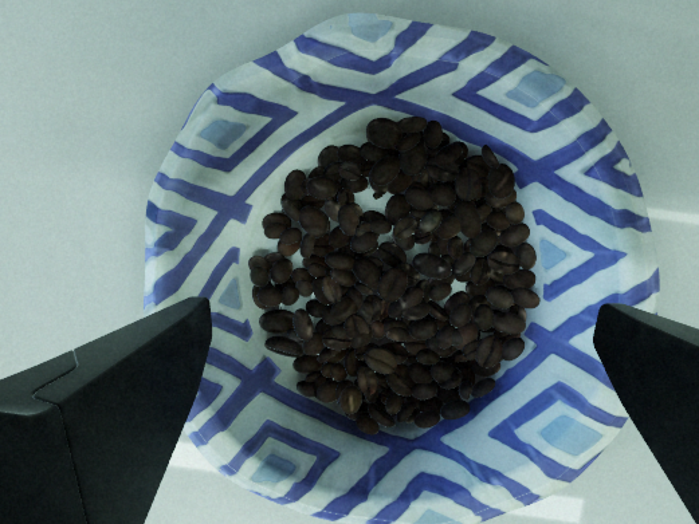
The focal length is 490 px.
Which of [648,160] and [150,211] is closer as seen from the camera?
[150,211]

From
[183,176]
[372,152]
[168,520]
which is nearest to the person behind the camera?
[183,176]

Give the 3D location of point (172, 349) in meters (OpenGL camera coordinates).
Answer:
(-0.032, -0.016, -0.088)

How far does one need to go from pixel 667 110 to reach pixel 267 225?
0.143 meters

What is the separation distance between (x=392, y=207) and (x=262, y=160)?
0.047 metres

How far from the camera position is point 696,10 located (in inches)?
6.71

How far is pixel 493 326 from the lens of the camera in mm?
172

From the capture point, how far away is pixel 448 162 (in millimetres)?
160

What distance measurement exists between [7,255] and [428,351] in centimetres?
15.7

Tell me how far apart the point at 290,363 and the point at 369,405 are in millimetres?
32

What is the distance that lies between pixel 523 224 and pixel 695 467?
97 mm

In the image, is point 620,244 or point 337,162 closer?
point 620,244

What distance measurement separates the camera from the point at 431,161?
0.163m

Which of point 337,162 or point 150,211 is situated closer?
point 150,211

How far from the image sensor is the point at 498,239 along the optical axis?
0.173 m

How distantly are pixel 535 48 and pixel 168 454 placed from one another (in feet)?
0.546

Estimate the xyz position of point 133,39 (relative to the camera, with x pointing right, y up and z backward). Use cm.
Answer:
(-7.6, 7.8, -16.7)

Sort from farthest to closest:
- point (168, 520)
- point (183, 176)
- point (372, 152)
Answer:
1. point (168, 520)
2. point (372, 152)
3. point (183, 176)

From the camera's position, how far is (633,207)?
140mm

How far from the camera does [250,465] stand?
148 millimetres

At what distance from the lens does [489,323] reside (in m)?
0.171

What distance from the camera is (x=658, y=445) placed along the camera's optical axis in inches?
3.67

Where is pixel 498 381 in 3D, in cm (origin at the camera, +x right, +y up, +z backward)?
(5.1, -4.1, -17.3)
